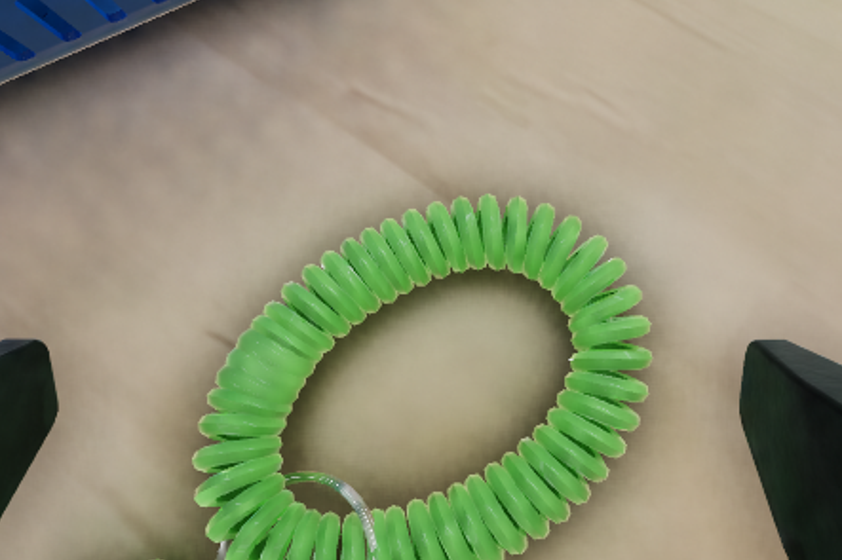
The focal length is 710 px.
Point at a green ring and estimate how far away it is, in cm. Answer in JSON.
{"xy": [413, 257], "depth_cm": 9.5}
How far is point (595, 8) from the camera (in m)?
0.12
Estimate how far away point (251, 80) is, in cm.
11.5
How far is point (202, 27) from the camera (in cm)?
11.9
